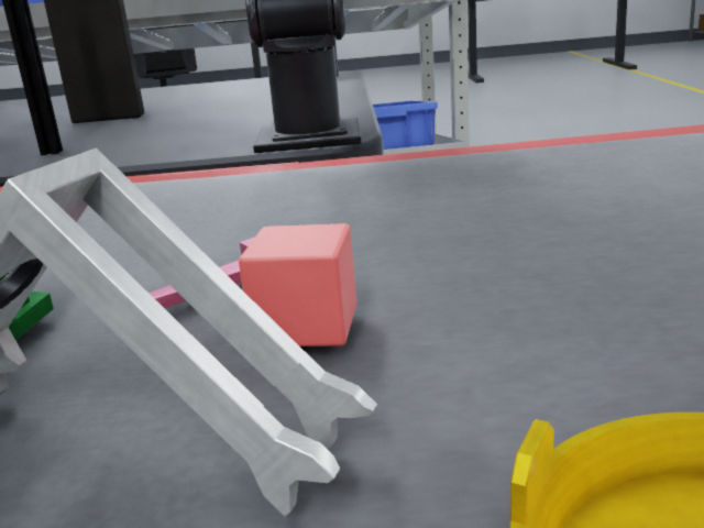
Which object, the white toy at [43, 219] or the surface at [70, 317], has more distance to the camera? the surface at [70, 317]
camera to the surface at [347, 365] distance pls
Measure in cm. 25.7 cm
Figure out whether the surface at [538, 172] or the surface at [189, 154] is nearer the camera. the surface at [538, 172]
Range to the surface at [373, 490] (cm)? 19.3 cm
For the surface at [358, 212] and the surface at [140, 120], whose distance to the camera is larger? the surface at [140, 120]
